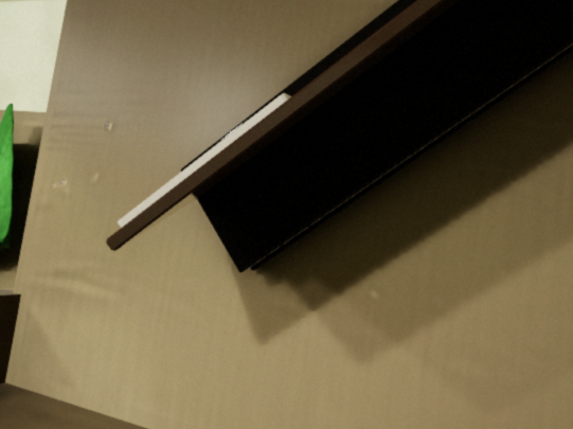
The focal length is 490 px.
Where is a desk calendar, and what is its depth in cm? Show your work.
Pixel: (453, 24)
Endpoints: (342, 43), (426, 152)
Size in pixels = √((426 - 342)² + (152 - 43)²) = 138 px
Real size ≈ 7.3 cm
Distance = focal length × real size / size in pixels = 490 × 7.3 / 138 = 25.9 cm
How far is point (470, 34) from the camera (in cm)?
24.0
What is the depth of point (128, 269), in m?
0.317
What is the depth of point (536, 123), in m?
0.246
